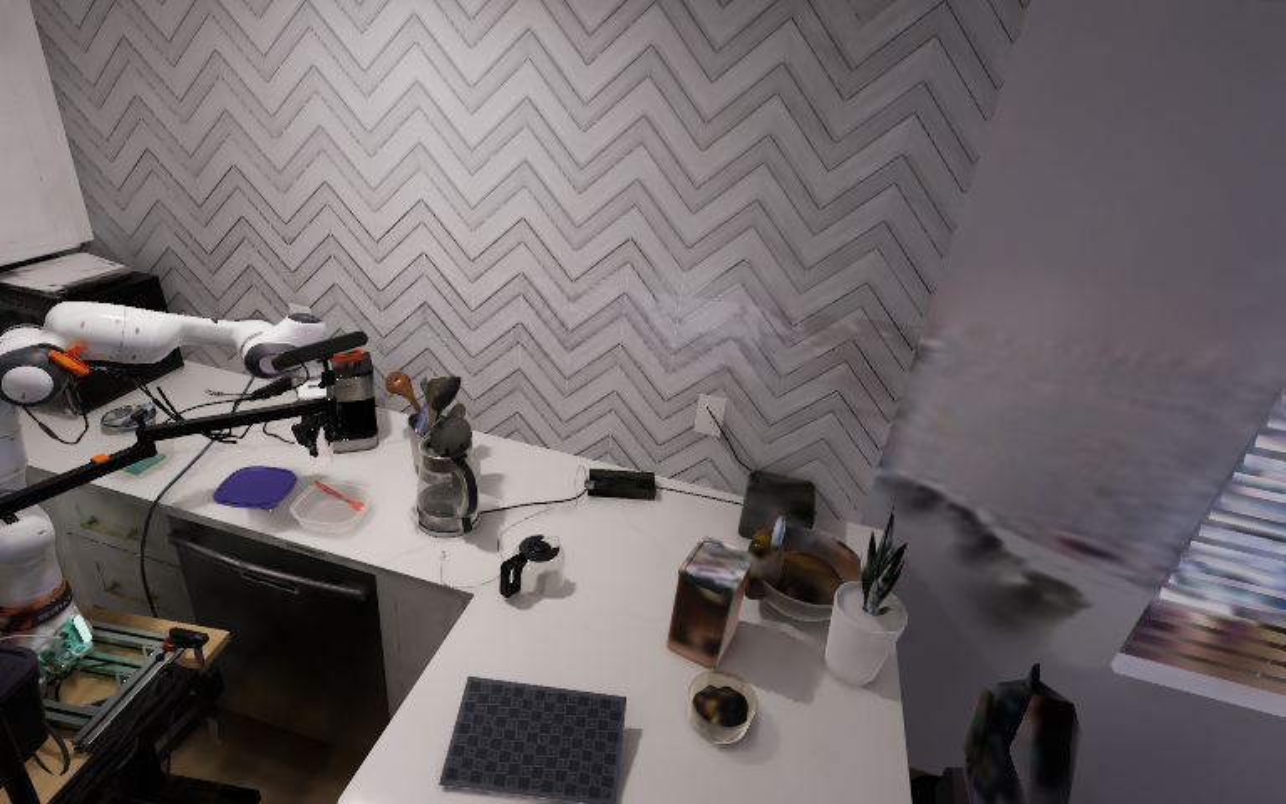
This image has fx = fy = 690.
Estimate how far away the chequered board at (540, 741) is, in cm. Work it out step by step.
Real span: about 30.1 cm
Edge pixels: (454, 730), (620, 752)
Span in the image = sqrt((620 - 454)^2 + (752 - 730)^2) = 167 px
Depth = focal length * real span / span in the image = 690 * 30.1 / 167 = 124.4 cm
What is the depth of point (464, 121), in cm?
174.2
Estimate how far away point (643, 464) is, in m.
2.061
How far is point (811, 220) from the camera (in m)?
1.631
